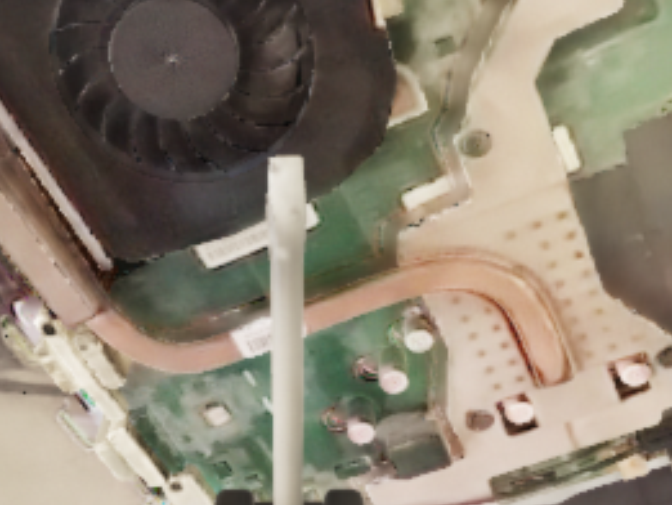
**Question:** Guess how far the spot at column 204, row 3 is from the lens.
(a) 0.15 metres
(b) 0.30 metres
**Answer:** (a) 0.15 metres

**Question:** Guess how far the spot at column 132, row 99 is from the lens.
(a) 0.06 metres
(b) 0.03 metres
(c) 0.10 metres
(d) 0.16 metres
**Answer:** (d) 0.16 metres

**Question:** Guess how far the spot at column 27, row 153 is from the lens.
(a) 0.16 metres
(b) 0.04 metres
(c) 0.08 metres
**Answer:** (a) 0.16 metres

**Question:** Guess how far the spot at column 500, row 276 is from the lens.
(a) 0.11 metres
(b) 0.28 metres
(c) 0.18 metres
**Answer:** (c) 0.18 metres

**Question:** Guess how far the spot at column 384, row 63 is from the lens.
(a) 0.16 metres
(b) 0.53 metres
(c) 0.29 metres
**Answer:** (a) 0.16 metres

